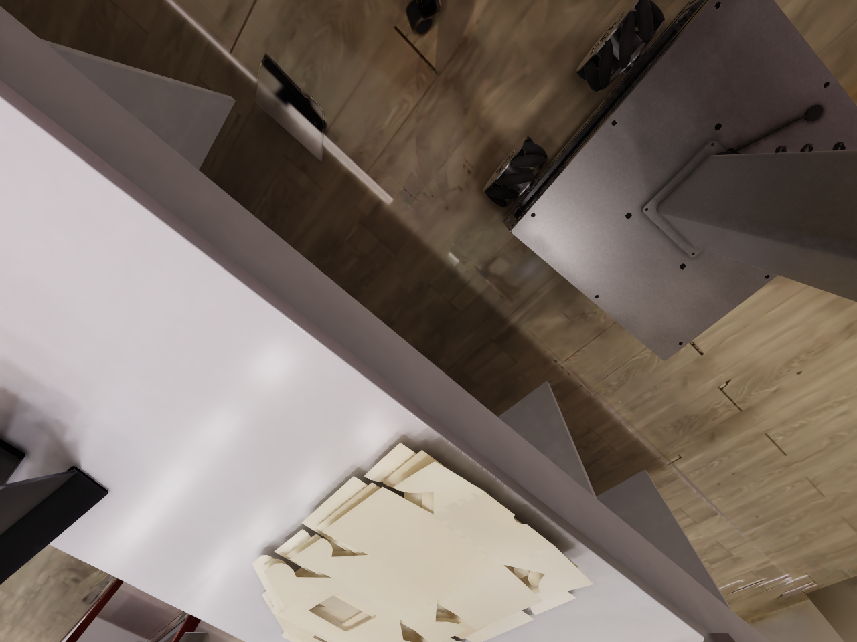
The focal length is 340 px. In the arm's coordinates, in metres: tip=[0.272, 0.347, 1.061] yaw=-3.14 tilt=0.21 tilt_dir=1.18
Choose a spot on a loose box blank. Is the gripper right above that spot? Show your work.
Loose box blank: at (318, 513)
Where the gripper would land: (458, 198)
Offset right in the image ≈ -0.172 m
Offset up in the image ≈ -0.323 m
Image right, in the arm's axes = (cos(yaw), sin(yaw)) = (cos(-3.14), sin(-3.14)) = (-1.000, -0.002)
Image up, in the arm's axes = (-sin(yaw), cos(yaw)) = (0.002, -1.000)
Move = offset right × image right + offset up × image up = -0.172 × (-1.000, -0.002) + (-0.323) × (0.002, -1.000) = (0.171, 0.323) m
Goal = tip + move = (0.272, 0.347) + (0.171, 0.323) = (0.443, 0.670) m
Distance to move = √(0.171² + 0.323²) = 0.365 m
Lined up (within 0.02 m)? 0.365 ≥ 0.02, so no
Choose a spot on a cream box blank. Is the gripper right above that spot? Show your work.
Cream box blank: at (416, 541)
Where the gripper would land: (458, 198)
Offset right in the image ≈ -0.042 m
Offset up in the image ≈ -0.353 m
Image right, in the arm's axes = (cos(yaw), sin(yaw)) = (cos(-3.14), sin(-3.14)) = (-1.000, -0.002)
Image up, in the arm's axes = (-sin(yaw), cos(yaw)) = (0.002, -1.000)
Move = offset right × image right + offset up × image up = -0.042 × (-1.000, -0.002) + (-0.353) × (0.002, -1.000) = (0.041, 0.353) m
Goal = tip + move = (0.272, 0.347) + (0.041, 0.353) = (0.313, 0.700) m
Distance to move = √(0.041² + 0.353²) = 0.355 m
Lined up (within 0.02 m)? 0.355 ≥ 0.02, so no
